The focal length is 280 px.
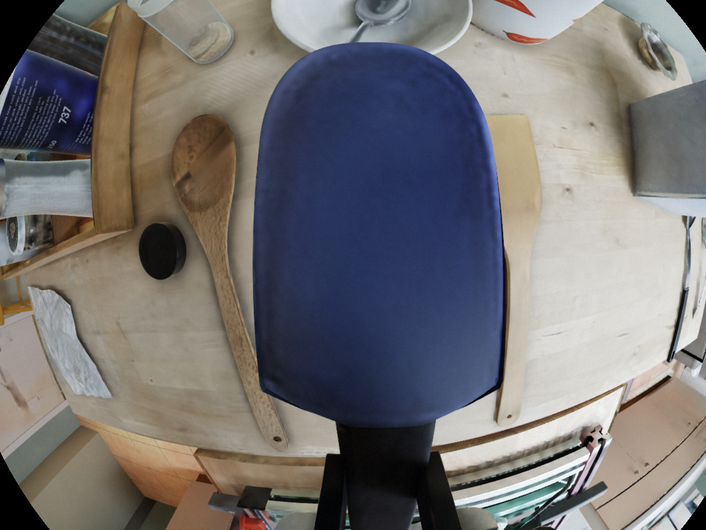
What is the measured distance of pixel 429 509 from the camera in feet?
0.20

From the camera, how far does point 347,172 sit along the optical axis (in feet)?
0.22

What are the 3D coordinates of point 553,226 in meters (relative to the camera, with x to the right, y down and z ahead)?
(0.177, -0.036, 0.202)

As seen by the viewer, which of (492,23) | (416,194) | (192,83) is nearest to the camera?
(416,194)

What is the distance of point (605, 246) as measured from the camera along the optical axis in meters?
0.20

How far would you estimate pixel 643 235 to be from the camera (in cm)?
19.6

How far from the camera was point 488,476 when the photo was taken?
0.25 m

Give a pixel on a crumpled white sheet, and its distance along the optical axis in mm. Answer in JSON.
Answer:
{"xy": [62, 348], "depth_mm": 244}

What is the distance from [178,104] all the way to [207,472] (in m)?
0.46

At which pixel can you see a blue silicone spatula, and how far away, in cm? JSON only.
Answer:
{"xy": [422, 312], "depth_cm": 6.9}

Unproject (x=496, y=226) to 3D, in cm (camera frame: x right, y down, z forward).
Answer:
(3.8, -1.0, 6.7)

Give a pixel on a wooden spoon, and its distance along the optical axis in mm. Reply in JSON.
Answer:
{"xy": [198, 178], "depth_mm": 201}

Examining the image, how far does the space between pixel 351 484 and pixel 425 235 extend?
0.09 m

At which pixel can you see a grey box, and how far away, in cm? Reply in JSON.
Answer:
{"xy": [655, 144], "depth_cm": 14.4}

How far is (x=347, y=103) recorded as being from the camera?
0.215 feet

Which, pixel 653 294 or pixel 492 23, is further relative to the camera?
pixel 653 294

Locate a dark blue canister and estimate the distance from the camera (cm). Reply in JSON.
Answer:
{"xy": [81, 132], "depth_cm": 15.4}

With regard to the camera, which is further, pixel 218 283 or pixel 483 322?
pixel 218 283

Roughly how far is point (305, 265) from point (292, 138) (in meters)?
0.03

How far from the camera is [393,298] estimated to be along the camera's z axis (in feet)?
0.23

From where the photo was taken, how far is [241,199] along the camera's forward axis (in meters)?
0.21

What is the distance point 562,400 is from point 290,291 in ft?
1.12
